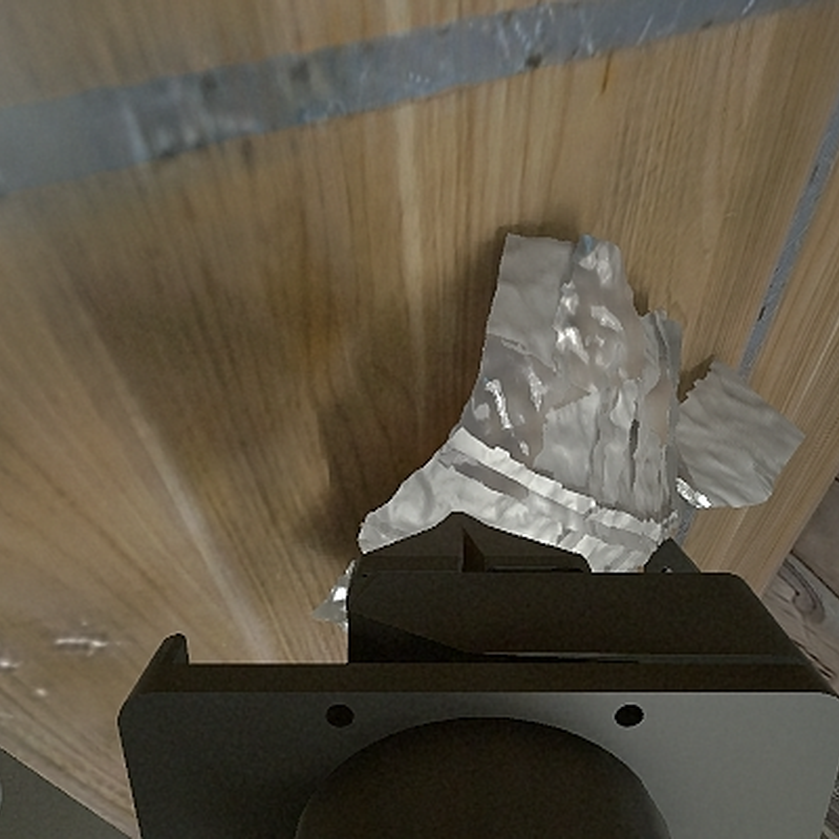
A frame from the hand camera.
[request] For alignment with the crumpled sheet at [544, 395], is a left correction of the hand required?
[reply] nope
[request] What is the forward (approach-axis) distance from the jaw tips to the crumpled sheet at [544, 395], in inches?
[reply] 2.0 in
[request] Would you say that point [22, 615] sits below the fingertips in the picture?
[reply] yep
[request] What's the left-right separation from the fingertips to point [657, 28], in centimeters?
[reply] 7.3 cm right
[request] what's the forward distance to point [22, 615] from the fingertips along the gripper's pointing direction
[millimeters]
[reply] 34 mm
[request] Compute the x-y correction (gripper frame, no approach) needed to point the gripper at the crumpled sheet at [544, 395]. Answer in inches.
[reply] 1.3 in right and 1.0 in up
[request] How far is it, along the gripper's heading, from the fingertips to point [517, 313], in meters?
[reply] 0.060 m
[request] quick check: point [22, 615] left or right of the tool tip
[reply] left
